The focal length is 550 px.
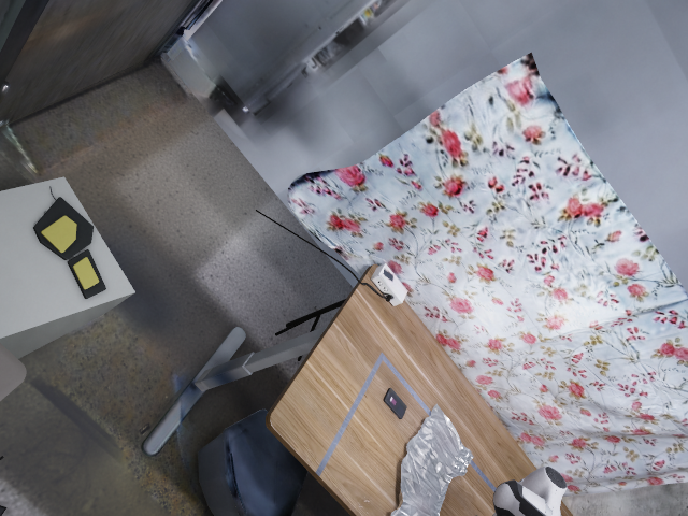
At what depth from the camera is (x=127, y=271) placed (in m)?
2.27

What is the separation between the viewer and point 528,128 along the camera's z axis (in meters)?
1.44

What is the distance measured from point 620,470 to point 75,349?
2122 millimetres

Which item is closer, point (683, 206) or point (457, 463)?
point (457, 463)

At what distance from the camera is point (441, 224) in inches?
68.73

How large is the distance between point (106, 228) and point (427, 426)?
1489 millimetres

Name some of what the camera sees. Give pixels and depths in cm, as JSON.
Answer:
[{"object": "floral curtain", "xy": [620, 326], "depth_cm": 174.5}, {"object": "aluminum foil", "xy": [449, 459], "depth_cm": 190.4}, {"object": "black yellow polygonal slab", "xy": [62, 235], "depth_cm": 183.3}, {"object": "white box", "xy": [32, 296], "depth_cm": 173.1}]

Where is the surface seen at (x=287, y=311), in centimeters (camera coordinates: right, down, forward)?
(-28.3, 26.8, 277.3)

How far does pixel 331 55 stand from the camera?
2377 mm

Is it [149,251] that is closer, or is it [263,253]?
[149,251]

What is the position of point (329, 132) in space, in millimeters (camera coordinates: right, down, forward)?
(-68, -597, 2614)

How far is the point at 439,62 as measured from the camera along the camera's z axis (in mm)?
2195

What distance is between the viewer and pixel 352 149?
261.6 cm

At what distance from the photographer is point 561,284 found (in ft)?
5.66

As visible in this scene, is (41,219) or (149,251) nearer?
(41,219)

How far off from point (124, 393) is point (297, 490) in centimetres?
75.0

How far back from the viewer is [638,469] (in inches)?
81.62

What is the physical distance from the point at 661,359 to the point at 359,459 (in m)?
1.03
